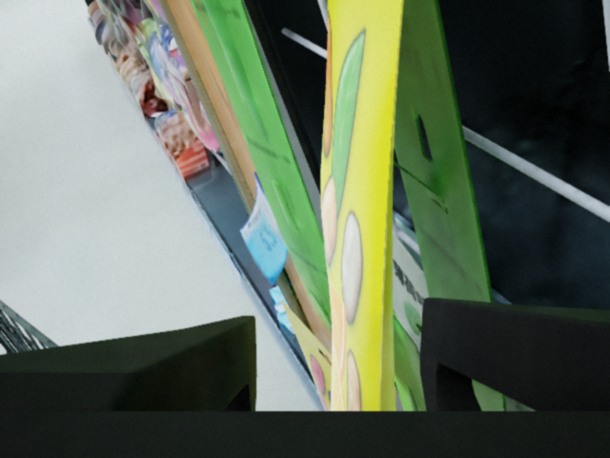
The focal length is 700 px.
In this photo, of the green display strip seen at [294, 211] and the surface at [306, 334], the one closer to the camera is the green display strip seen at [294, 211].
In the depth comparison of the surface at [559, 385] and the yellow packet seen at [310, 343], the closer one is the surface at [559, 385].
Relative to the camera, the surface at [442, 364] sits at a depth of 110 millimetres.
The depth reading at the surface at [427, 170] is 184 millimetres.
